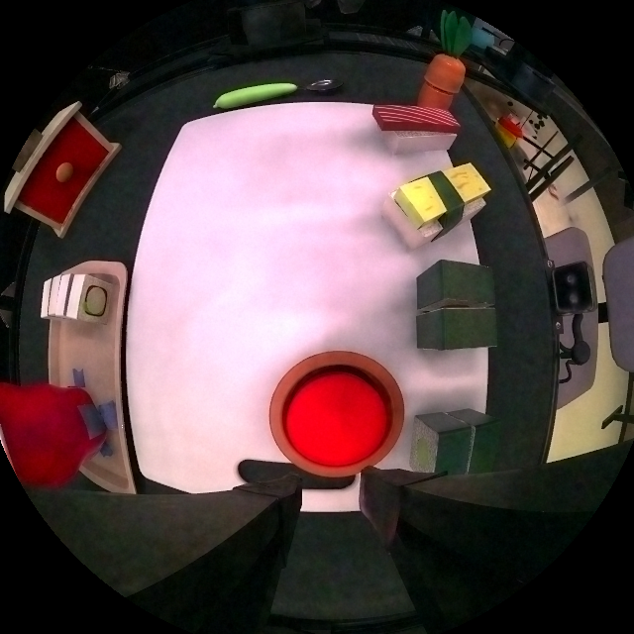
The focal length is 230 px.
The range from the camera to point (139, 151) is 17.7 centimetres.
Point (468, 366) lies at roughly 13.6 centimetres from the camera.
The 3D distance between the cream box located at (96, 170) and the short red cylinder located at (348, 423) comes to 39.9 centimetres.
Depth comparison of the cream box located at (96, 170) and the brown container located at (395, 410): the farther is the cream box.
